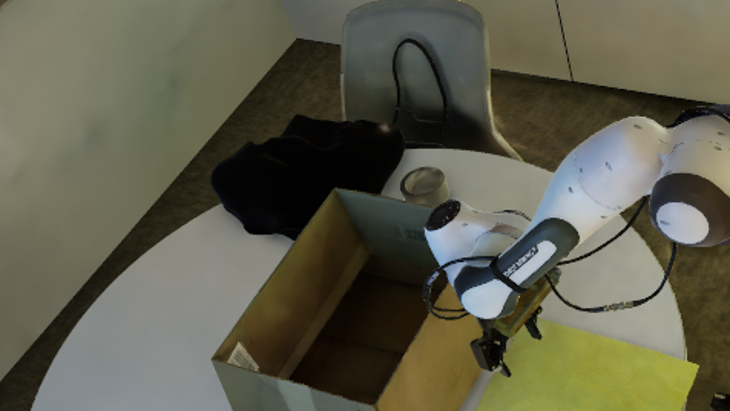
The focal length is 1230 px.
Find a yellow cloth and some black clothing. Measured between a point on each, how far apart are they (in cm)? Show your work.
Yellow cloth: at (606, 390), depth: about 226.3 cm
Black clothing: at (275, 193), depth: about 282.3 cm
Gap in the image plane: about 76.3 cm
Depth gap = 282.3 - 226.3 = 56.0 cm
Total distance = sqrt(gap in the image plane^2 + depth gap^2) = sqrt(76.3^2 + 56.0^2) = 94.6 cm
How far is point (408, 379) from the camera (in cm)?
213.2
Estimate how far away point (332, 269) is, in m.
2.464
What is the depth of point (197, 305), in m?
2.731
